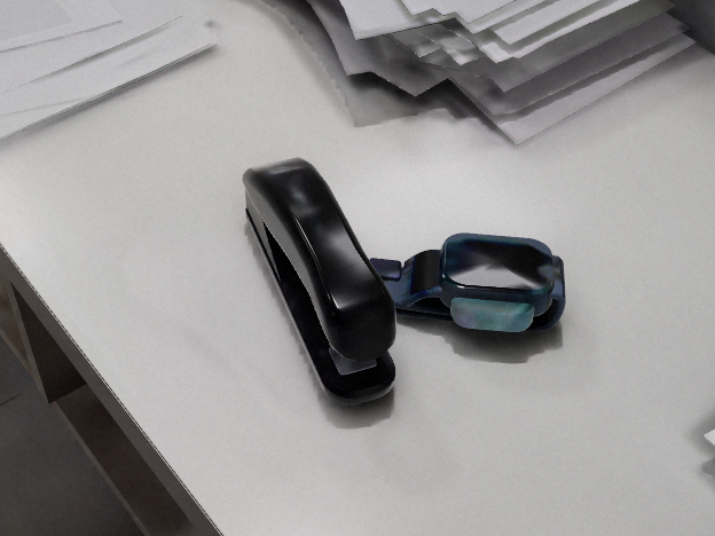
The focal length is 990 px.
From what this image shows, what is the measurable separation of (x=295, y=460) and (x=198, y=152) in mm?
185

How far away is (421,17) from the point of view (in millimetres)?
504

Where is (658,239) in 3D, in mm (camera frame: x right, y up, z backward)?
(142, 13, -467)

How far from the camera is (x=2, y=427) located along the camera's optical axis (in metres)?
1.193

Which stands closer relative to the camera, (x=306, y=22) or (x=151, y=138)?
(x=151, y=138)

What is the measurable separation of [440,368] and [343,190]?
11.4 cm

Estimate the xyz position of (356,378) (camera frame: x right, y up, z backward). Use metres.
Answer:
(0.000, -0.044, -0.391)

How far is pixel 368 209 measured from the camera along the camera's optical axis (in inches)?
18.58

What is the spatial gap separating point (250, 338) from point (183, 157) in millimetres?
121

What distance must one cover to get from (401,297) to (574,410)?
0.085 meters

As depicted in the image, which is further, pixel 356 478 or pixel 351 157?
pixel 351 157

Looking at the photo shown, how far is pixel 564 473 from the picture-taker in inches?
14.80

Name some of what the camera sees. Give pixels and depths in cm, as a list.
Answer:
- smartwatch (472, 263): 41.4 cm
- black stapler (329, 308): 36.8 cm

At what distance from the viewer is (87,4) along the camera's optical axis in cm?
56.6

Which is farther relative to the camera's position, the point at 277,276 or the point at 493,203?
the point at 493,203

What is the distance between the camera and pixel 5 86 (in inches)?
19.98

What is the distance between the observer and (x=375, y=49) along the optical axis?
1.796 feet

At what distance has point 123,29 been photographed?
0.554m
